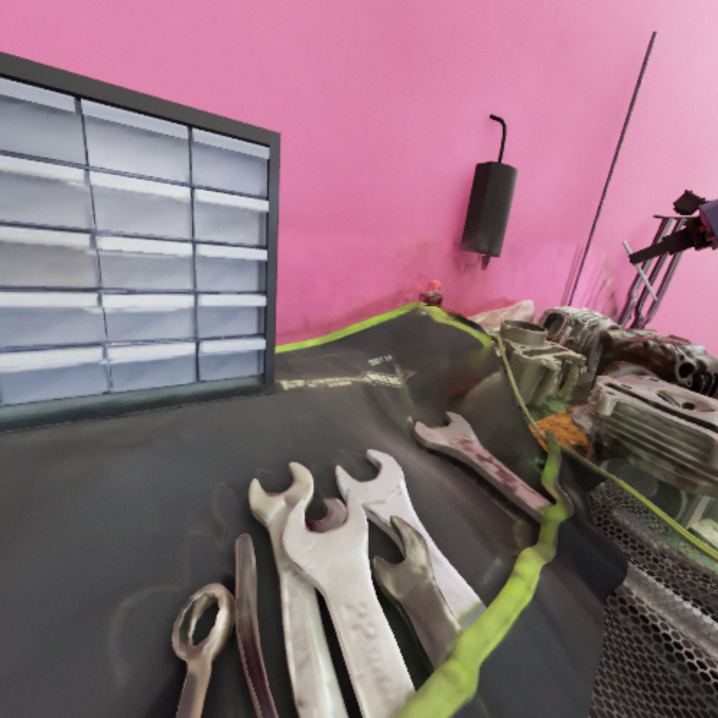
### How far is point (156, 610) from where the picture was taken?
137 millimetres.

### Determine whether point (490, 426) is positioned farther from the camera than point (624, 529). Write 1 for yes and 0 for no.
1

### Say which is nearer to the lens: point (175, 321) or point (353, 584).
Point (353, 584).

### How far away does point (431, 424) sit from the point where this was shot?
340 millimetres.

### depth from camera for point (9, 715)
112 millimetres.

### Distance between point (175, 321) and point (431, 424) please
258 millimetres.

